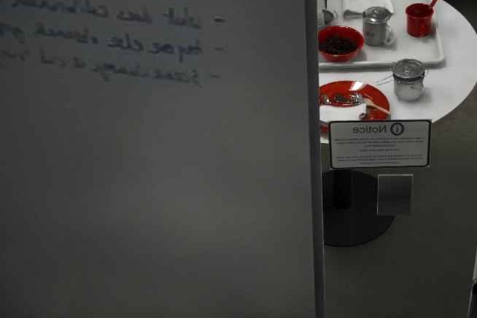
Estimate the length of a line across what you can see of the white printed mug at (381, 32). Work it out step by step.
True size ≈ 10.5 cm
Edge pixels: (362, 32), (393, 32)
Apparent size = 393 - 362 = 31 px
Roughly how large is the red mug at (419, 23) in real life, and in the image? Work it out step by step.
True size ≈ 11.8 cm
Edge pixels: (419, 2), (419, 37)
Apparent size = 37 - 2 = 35 px
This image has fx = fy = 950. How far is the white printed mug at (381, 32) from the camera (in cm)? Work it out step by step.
Distance from the camera = focal length · true size / apparent size = 950 · 10.5 / 31 = 321.8 cm
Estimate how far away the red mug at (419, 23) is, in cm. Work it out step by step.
Distance from the camera = focal length · true size / apparent size = 950 · 11.8 / 35 = 320.3 cm
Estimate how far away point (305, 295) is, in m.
2.204
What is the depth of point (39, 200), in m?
2.031
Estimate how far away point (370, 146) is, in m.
1.871
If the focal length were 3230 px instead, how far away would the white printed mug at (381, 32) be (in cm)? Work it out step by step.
Distance from the camera = focal length · true size / apparent size = 3230 · 10.5 / 31 = 1094.0 cm
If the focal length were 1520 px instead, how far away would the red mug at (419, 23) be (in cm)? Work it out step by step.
Distance from the camera = focal length · true size / apparent size = 1520 · 11.8 / 35 = 512.5 cm
